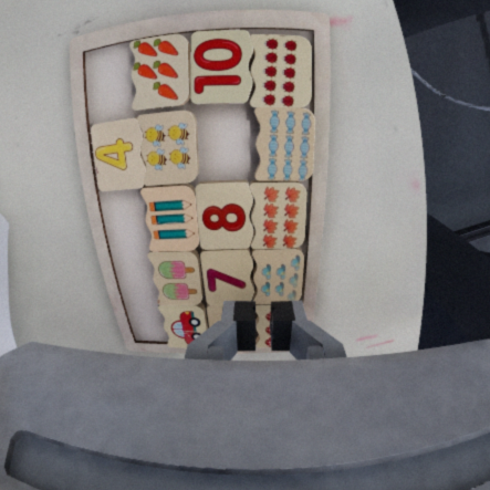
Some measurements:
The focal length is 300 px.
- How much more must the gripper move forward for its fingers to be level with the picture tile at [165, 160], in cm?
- 2.4 centimetres.
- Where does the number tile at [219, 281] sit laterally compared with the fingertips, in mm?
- 23 millimetres left.
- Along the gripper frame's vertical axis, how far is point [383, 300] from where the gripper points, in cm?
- 2.2 centimetres down.
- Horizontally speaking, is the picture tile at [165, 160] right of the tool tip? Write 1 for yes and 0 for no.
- 0
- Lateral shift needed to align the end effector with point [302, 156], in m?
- 0.019 metres right.
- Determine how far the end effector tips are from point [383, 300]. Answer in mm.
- 93 millimetres.
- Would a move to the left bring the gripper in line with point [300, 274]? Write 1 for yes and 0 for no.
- 0
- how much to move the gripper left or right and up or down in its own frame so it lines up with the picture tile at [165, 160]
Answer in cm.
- 4.7 centimetres left, 6.8 centimetres up.
